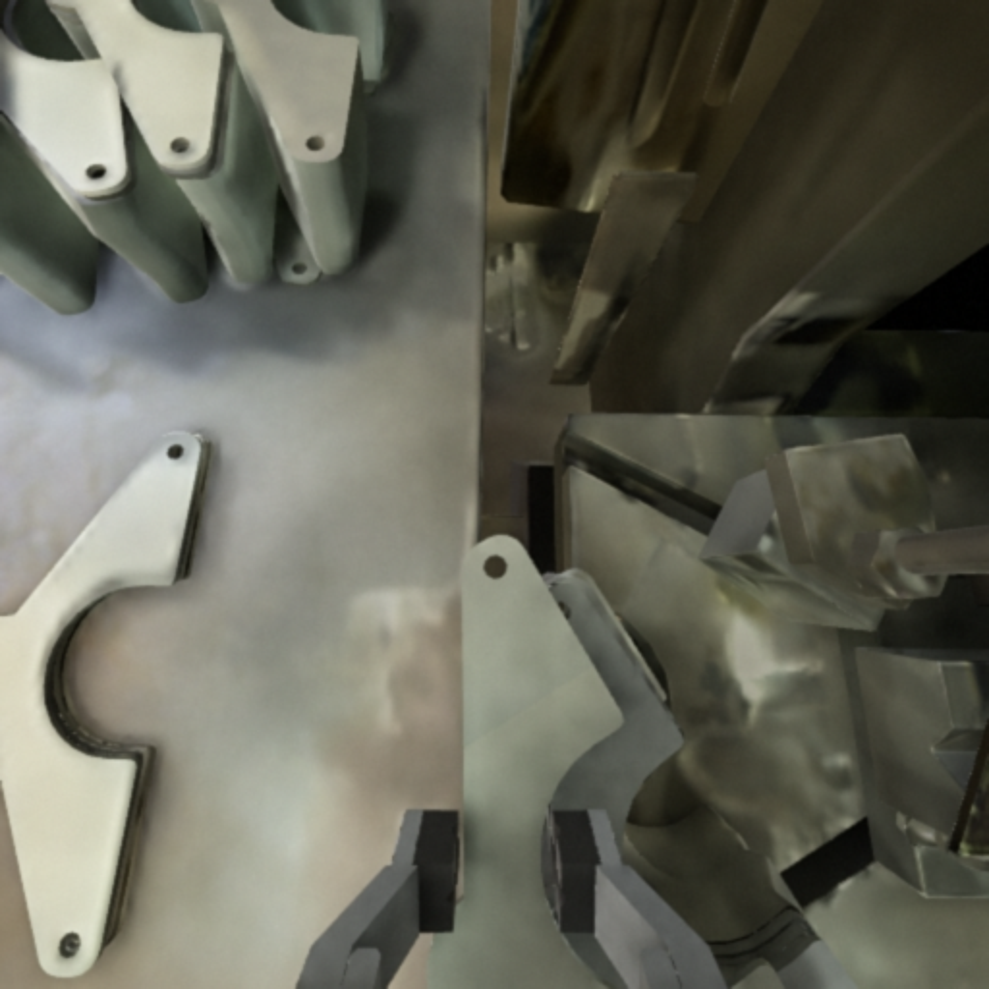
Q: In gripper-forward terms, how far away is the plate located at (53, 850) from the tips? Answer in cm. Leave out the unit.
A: 3.1
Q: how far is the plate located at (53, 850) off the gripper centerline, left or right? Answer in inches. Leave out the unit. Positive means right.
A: -6.5
